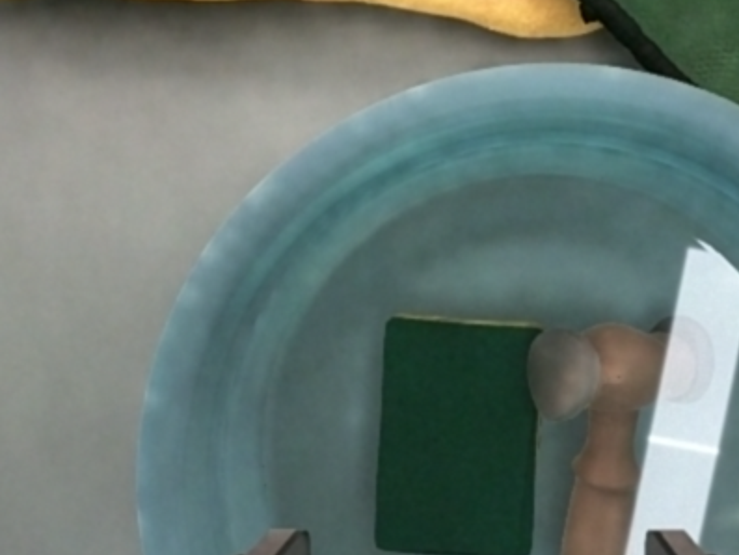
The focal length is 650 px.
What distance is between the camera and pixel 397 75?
11.83 inches

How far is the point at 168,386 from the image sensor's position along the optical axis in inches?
8.27

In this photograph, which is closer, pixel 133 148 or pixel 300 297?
pixel 300 297

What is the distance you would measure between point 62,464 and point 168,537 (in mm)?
139

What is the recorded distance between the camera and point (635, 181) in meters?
0.222

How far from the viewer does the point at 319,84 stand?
30.7cm

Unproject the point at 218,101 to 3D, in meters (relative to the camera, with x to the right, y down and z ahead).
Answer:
(-0.063, -0.077, 0.315)

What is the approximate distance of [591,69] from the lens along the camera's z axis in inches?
7.38

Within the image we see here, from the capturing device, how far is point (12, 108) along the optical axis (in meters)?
0.332

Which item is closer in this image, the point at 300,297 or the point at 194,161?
the point at 300,297

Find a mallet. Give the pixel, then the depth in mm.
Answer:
(572,388), 224 mm

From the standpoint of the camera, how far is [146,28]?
12.66 inches

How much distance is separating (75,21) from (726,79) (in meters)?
0.287

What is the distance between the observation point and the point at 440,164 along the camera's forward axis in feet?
0.709

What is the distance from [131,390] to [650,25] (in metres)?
0.279

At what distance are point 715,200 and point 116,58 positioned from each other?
0.867 ft

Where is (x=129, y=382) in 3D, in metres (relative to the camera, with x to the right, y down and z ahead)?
(-0.106, 0.049, 0.320)
